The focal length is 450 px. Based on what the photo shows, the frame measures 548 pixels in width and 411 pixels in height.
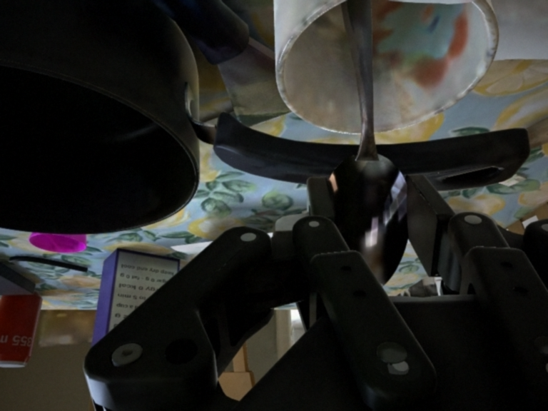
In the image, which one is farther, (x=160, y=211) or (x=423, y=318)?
(x=160, y=211)

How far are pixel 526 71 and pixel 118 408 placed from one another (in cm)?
34.5

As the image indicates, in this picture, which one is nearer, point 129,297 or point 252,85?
point 252,85

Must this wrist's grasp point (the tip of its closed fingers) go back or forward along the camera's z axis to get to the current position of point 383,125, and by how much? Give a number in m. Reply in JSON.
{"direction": "forward", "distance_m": 0.038}

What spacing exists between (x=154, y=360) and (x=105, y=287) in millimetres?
582

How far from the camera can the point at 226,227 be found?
564 mm

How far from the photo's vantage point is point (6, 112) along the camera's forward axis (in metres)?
0.338

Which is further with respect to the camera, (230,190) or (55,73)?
(230,190)

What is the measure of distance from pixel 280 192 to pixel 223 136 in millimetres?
250

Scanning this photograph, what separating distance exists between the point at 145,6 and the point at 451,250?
0.199m

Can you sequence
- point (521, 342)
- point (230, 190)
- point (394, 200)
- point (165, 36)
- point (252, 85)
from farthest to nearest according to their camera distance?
point (230, 190) > point (252, 85) > point (165, 36) > point (394, 200) > point (521, 342)

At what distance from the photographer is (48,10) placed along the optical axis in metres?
0.197

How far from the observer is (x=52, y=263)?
64.6 cm

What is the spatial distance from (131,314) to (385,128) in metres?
0.153

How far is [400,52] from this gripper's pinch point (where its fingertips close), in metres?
0.093

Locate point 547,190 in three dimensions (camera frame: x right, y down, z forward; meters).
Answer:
(0.304, -0.017, 0.500)

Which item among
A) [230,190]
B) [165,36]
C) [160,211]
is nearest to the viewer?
[165,36]

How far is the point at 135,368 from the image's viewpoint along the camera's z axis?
0.080 metres

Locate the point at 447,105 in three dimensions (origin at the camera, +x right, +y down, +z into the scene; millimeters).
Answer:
(75, -43, 194)

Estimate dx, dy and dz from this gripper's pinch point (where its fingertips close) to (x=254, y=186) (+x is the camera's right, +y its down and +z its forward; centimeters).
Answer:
(-5.5, -1.7, 29.7)

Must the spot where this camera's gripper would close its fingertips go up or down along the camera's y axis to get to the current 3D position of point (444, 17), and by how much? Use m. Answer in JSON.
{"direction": "up", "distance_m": 0.082}

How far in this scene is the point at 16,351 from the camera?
2.411 feet

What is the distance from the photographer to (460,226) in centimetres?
12.1

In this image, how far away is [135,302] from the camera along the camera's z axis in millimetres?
600

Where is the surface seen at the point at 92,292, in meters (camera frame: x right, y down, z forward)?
(-0.330, 0.157, 0.817)

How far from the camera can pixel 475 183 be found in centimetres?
23.1

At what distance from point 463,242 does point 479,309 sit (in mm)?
24
